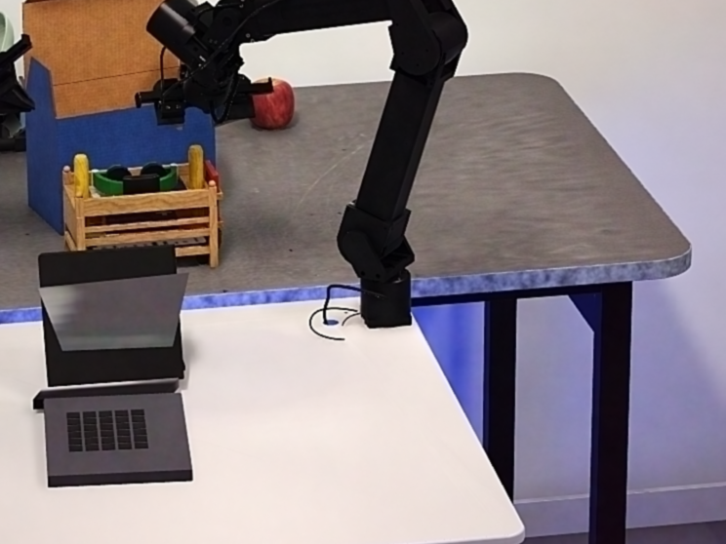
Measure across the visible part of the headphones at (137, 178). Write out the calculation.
True size ~ 10.8 cm
Edge pixels: (91, 182), (177, 175)
Size in pixels = sqrt((177 - 91)**2 + (182 - 175)**2) = 86 px
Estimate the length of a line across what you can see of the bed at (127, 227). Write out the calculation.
True size ~ 19.5 cm
Edge pixels: (64, 222), (217, 236)
Size in pixels = sqrt((217 - 64)**2 + (236 - 222)**2) = 154 px
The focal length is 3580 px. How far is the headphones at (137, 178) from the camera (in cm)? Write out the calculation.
Distance from the camera = focal length * true size / size in pixels = 3580 * 10.8 / 86 = 449.6 cm
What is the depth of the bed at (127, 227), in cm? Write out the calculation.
Distance from the camera = focal length * true size / size in pixels = 3580 * 19.5 / 154 = 453.3 cm
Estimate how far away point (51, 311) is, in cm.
412.5
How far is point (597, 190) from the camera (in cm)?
474.1
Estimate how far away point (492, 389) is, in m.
5.261
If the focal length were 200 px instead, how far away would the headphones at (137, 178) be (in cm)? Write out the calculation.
Distance from the camera = focal length * true size / size in pixels = 200 * 10.8 / 86 = 25.1 cm
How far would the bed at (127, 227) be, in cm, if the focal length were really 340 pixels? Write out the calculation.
Distance from the camera = focal length * true size / size in pixels = 340 * 19.5 / 154 = 43.1 cm
